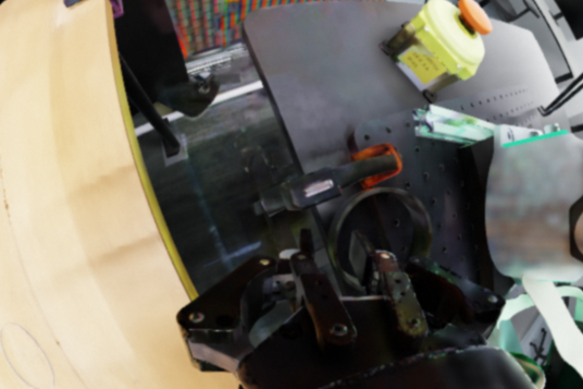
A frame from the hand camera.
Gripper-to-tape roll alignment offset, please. right 8.0 cm and up 0.0 cm
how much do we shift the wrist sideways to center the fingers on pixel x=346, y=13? right 3.4 cm
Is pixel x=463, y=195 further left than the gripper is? no
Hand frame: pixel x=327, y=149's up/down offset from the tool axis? up 6.0 cm
